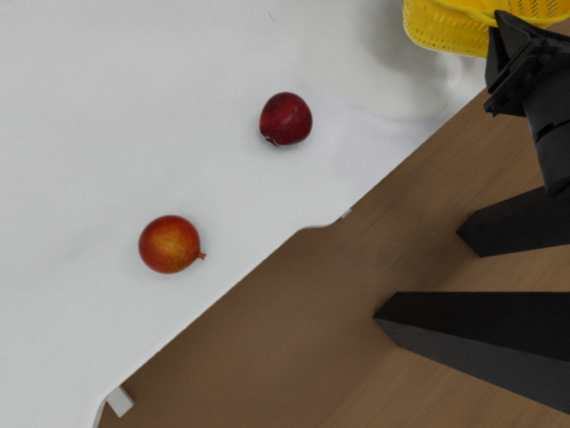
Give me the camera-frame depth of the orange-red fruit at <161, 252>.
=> 342 millimeters.
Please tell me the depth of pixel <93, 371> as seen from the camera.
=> 368 millimeters.
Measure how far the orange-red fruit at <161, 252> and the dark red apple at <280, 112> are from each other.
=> 227 millimeters.
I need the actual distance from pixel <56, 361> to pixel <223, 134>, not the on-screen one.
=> 358 millimeters.
